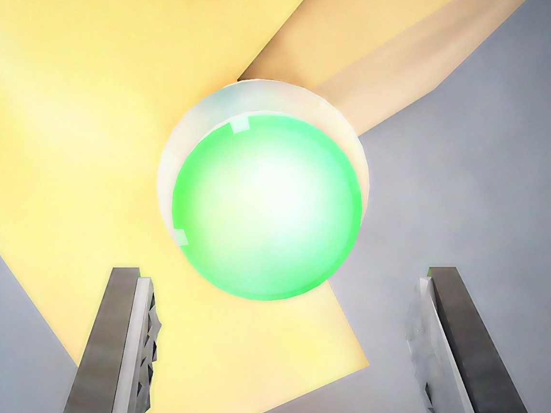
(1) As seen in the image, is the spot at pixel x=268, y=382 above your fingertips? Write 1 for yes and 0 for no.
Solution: 0.
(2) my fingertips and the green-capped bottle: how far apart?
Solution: approx 0.054 metres
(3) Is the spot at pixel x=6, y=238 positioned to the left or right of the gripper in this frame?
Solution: From what I can see, left.
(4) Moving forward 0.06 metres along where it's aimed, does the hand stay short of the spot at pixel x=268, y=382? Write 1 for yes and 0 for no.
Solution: 1
